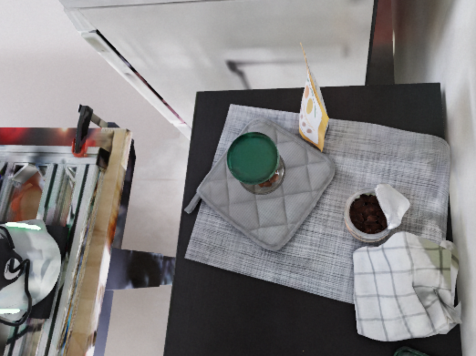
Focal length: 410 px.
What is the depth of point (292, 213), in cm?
75.3
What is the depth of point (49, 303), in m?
0.769
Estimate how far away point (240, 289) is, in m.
0.741
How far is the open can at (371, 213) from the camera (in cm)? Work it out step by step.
Real span ≈ 10.6 cm
Endpoints: (351, 234), (395, 189)
Span in the image = √((395 - 351)² + (234 - 189)²) = 63 px
Distance = focal length × real span / span in the image = 410 × 10.6 / 63 = 69.0 cm
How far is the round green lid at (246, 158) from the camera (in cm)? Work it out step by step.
Real span ≈ 9.1 cm
Endpoints: (227, 158), (279, 158)
Span in the image = 279 - 227 = 52 px
Distance = focal length × real span / span in the image = 410 × 9.1 / 52 = 71.8 cm
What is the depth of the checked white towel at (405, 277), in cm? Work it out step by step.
Real span ≈ 17.0 cm
Endpoints: (403, 231), (409, 338)
Span in the image = √((409 - 403)² + (338 - 231)²) = 107 px
Distance = focal length × real span / span in the image = 410 × 17.0 / 107 = 65.1 cm
